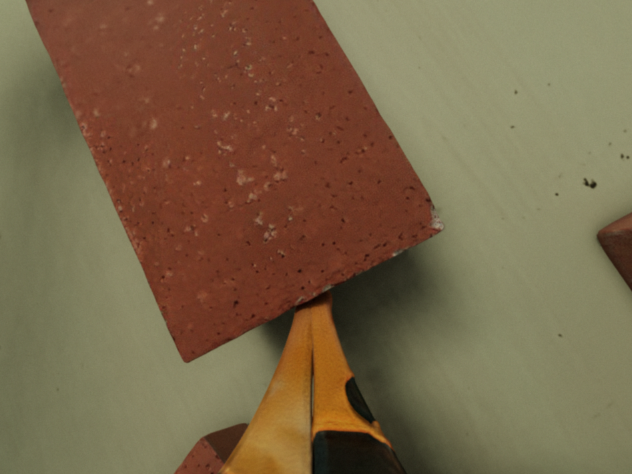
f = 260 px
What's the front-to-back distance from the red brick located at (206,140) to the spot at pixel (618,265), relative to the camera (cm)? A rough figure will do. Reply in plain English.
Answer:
From the camera, the spot at pixel (618,265) is more distant than the red brick located at (206,140) by 3 cm.
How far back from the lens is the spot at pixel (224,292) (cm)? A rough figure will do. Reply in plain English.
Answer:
The estimated depth of the spot at pixel (224,292) from the camera is 11 cm.
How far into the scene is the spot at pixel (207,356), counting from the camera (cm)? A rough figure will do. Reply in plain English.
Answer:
Relative to the camera, the spot at pixel (207,356) sits at a depth of 18 cm.
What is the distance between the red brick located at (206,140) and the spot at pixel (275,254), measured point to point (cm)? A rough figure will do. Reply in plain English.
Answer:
distance from the red brick located at (206,140) to the spot at pixel (275,254) is roughly 6 cm
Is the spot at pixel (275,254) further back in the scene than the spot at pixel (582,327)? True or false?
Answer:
false
